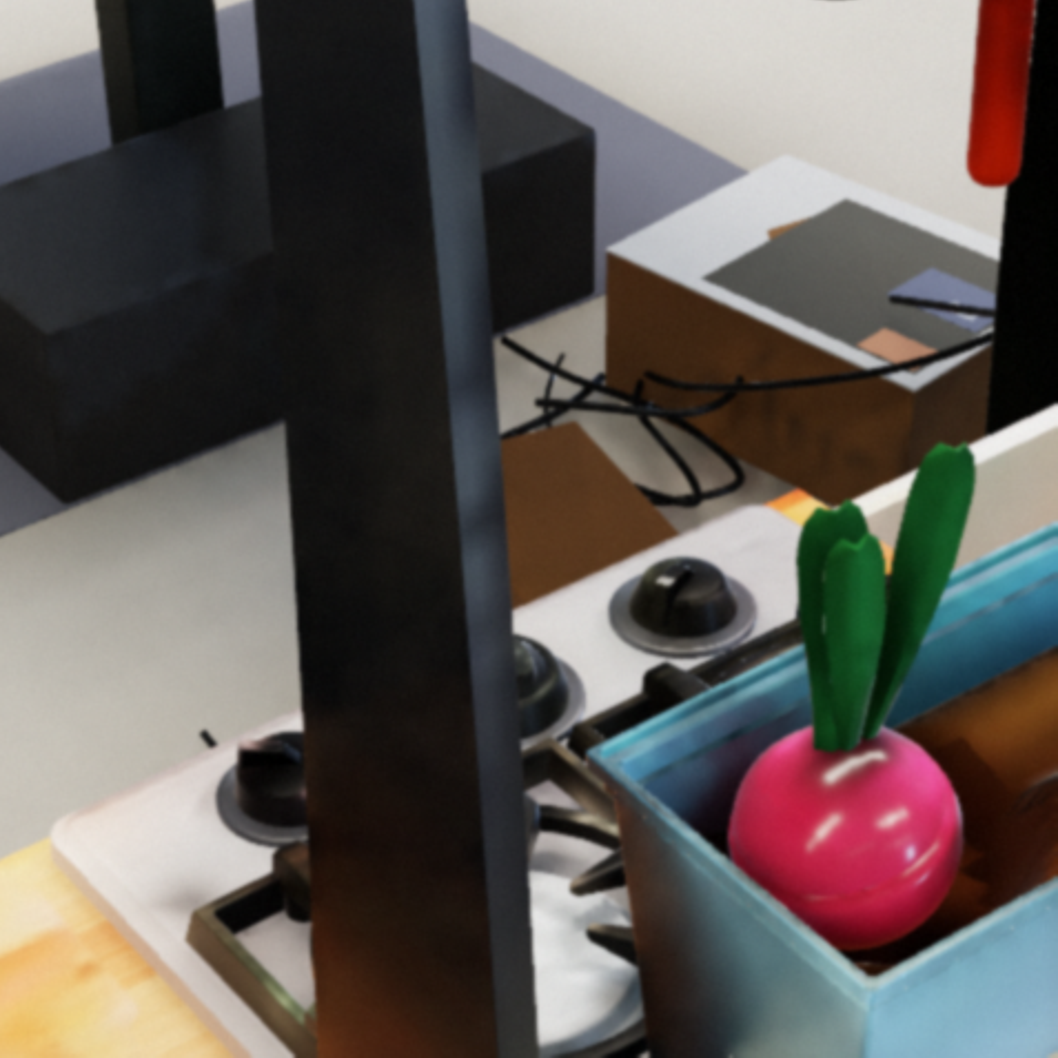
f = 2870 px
**Question:** How about the stove knob near x=684, y=608, does it exceed 1.9 in across? (yes/no)
**Answer:** No

**Question:** Of the toy radish near x=850, y=810 and the stove knob near x=684, y=608, which is a longer way from the camera?
**Answer:** stove knob

**Question:** Please determine how far apart the toy radish near x=850, y=810 and the stove knob near x=684, y=608 are. (in inches)
**Answer:** 12.0

